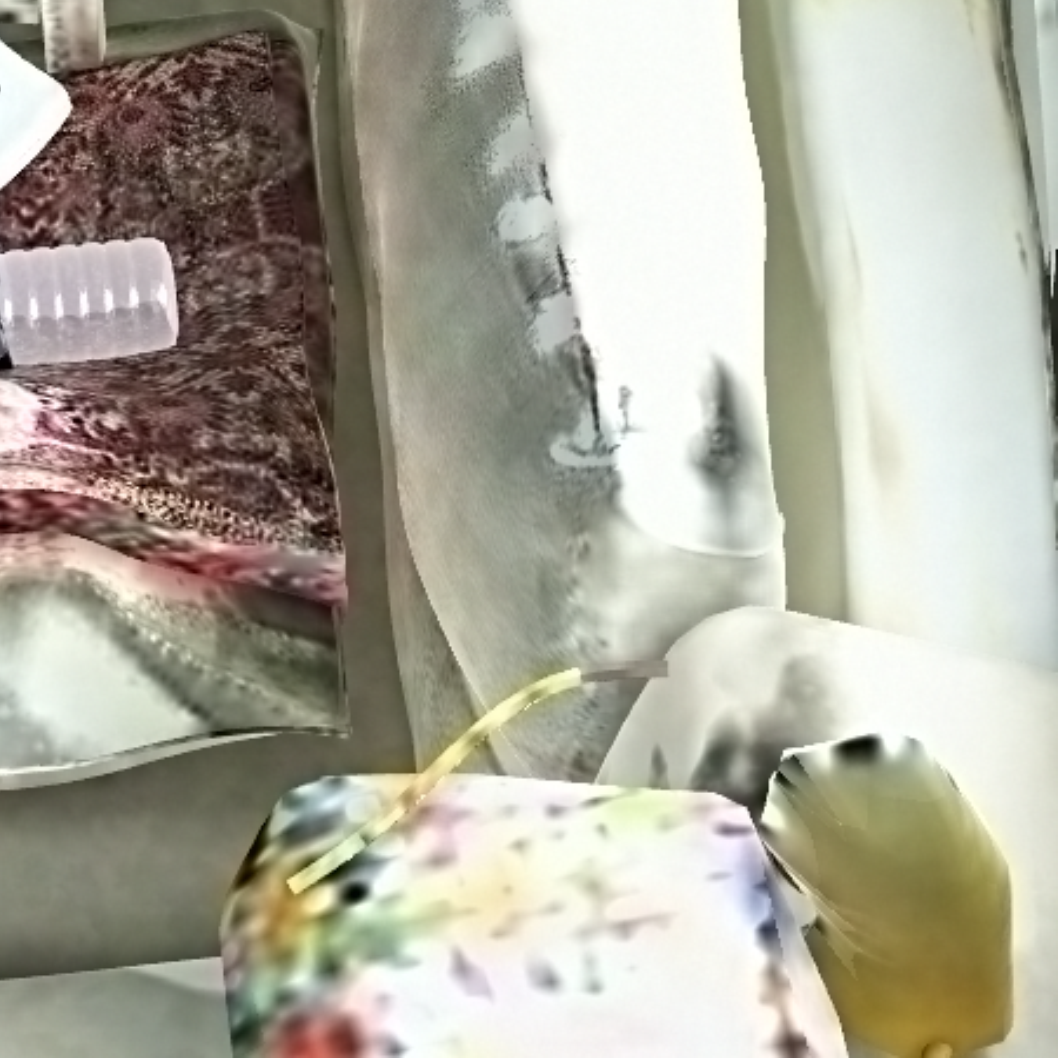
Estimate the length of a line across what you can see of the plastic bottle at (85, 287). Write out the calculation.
Actual size ≈ 6.0 cm
Edges: (81, 244), (92, 359)
Size in the image = √((92 − 81)² + (359 − 244)²) = 116 px
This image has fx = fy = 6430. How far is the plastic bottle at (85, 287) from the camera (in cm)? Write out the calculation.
Depth = focal length × actual size ÷ size in the image = 6430 × 6.0 ÷ 116 = 332.6 cm
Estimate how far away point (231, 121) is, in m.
3.411
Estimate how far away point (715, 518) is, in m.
2.856
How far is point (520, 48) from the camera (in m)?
3.102
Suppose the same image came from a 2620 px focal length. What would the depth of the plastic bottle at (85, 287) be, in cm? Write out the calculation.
Depth = focal length × actual size ÷ size in the image = 2620 × 6.0 ÷ 116 = 135.5 cm
